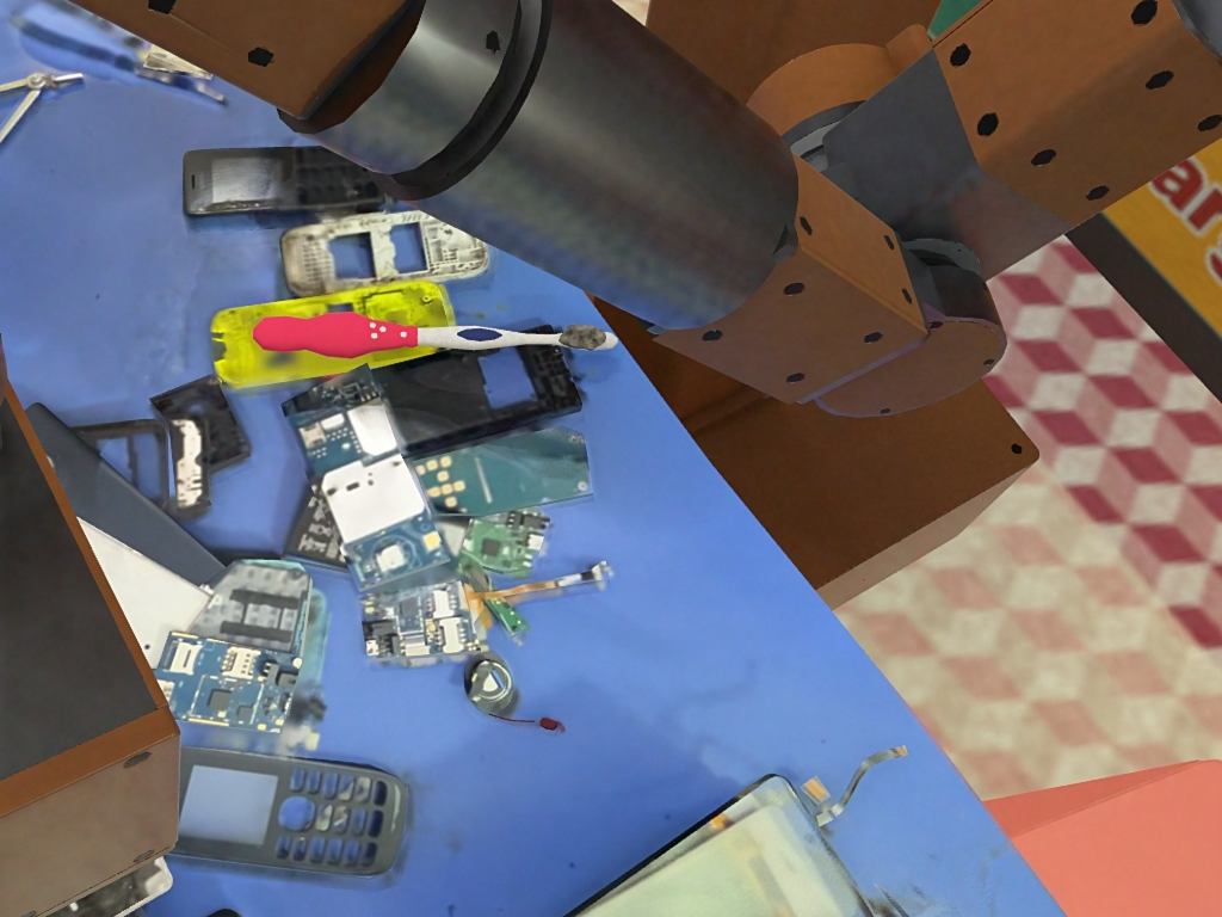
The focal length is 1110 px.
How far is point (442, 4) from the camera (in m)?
0.188
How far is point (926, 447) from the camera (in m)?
1.134
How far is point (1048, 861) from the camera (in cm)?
75.3
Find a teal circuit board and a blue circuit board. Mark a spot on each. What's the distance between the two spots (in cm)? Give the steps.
Teal circuit board: at (549, 453), depth ~ 54.7 cm
Blue circuit board: at (251, 695), depth ~ 46.1 cm
Difference in the image plane ~ 15.6 cm
Depth difference = 54.7 - 46.1 = 8.6 cm
Straight-line distance = sqrt(difference in the image plane**2 + depth difference**2) = sqrt(15.6**2 + 8.6**2) = 17.8 cm
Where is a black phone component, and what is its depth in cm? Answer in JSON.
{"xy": [303, 545], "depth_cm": 51.0}
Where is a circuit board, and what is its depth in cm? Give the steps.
Location: (383, 503)
Opposite edges: (317, 500), (404, 463)
Size in the image = sqrt((404 - 317)**2 + (500 - 463)**2) = 95 px
Actual size ~ 4.3 cm
Depth = focal length * actual size / size in the image = 1110 * 4.3 / 95 = 50.2 cm
